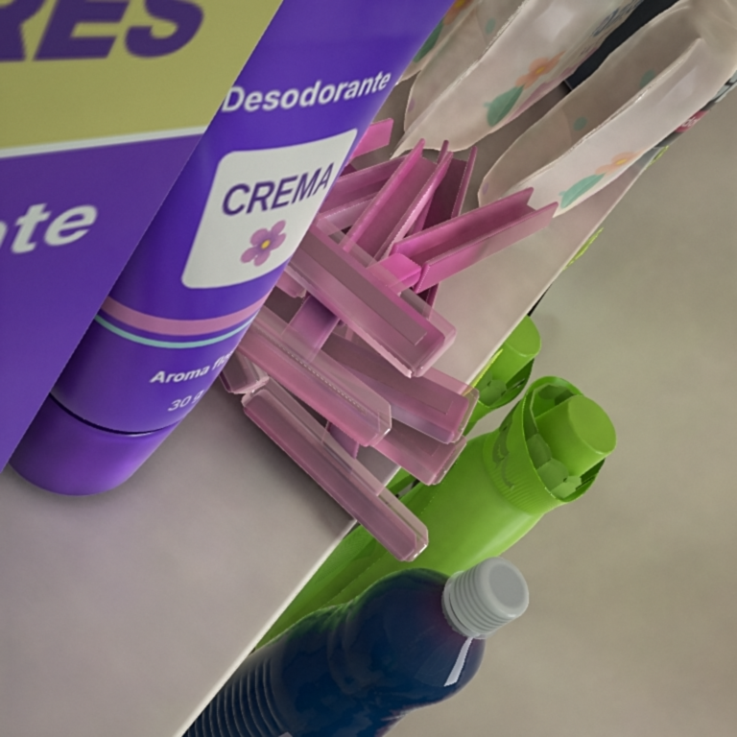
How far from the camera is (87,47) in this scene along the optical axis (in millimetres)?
77

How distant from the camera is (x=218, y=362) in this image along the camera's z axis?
0.155m

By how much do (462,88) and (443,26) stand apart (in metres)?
0.023

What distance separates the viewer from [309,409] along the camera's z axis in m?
0.220

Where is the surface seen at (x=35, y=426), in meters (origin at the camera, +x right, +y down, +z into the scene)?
(-0.055, 0.010, 0.159)

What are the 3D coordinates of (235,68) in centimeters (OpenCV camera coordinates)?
(-1.3, -2.9, 9.3)

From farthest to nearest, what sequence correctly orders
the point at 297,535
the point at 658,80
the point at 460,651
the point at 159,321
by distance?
1. the point at 460,651
2. the point at 658,80
3. the point at 297,535
4. the point at 159,321

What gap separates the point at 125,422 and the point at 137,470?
33 mm

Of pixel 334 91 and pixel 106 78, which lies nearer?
pixel 106 78

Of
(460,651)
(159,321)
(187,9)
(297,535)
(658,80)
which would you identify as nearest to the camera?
(187,9)

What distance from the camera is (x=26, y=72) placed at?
0.075 meters

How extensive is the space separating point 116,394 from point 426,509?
1.345 ft

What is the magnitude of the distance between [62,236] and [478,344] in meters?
0.183

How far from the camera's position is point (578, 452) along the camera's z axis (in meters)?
0.501

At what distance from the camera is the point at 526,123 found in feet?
1.213

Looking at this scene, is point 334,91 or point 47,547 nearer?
point 334,91

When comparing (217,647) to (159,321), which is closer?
(159,321)

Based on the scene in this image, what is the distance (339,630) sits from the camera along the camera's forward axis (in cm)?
47.8

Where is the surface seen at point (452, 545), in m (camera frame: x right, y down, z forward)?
(0.046, 0.098, 0.532)

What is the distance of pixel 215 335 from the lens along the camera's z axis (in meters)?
0.146

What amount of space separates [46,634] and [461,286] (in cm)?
16.3

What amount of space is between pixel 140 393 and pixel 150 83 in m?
0.071

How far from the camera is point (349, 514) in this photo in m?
0.210
